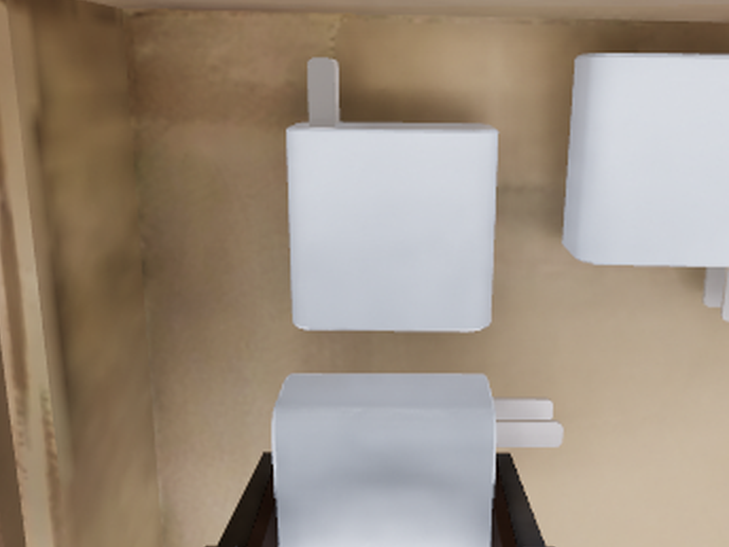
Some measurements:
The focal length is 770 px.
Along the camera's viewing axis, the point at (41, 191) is 16cm out.
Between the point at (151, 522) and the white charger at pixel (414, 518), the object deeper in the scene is the point at (151, 522).
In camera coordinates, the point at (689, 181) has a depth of 18cm.
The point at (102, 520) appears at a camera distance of 20cm.
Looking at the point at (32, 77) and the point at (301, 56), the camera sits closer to the point at (32, 77).
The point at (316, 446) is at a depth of 17cm.
